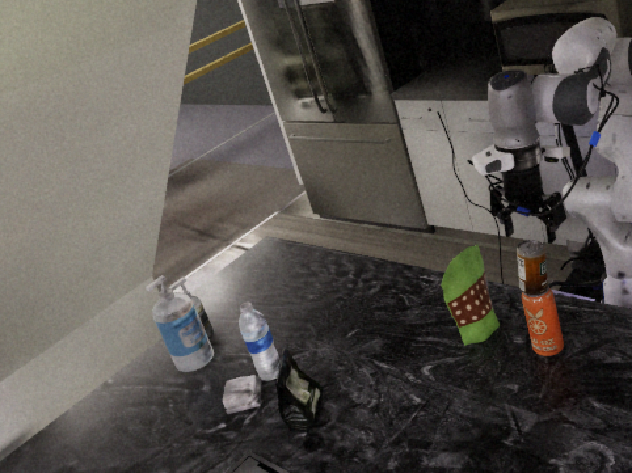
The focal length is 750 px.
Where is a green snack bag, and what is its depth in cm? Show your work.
Pixel: (477, 313)
Opposite edges: (457, 255), (479, 341)
Size in pixels = √((479 - 457)² + (341 - 255)²) = 89 px
Real size ≈ 21.3 cm
Depth = focal length · real size / size in pixels = 750 · 21.3 / 89 = 179.5 cm
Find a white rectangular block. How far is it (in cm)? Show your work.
Pixel: (244, 397)
Opposite edges: (223, 398), (260, 389)
Size in pixels = √((260 - 223)² + (398 - 389)²) = 38 px
Real size ≈ 9.0 cm
Depth = focal length · real size / size in pixels = 750 · 9.0 / 38 = 177.6 cm
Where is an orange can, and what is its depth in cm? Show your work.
Pixel: (538, 304)
Opposite edges: (527, 326), (558, 319)
Size in pixels = √((558 - 527)² + (326 - 319)²) = 32 px
Real size ≈ 6.6 cm
Depth = focal length · real size / size in pixels = 750 · 6.6 / 32 = 154.7 cm
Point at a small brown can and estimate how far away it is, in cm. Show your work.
Pixel: (536, 264)
Opposite edges: (530, 240), (534, 295)
Size in pixels = √((534 - 530)² + (295 - 240)²) = 55 px
Real size ≈ 11.5 cm
Depth = focal length · real size / size in pixels = 750 · 11.5 / 55 = 156.8 cm
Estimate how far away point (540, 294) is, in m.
1.55
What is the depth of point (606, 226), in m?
1.79
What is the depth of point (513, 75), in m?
1.40
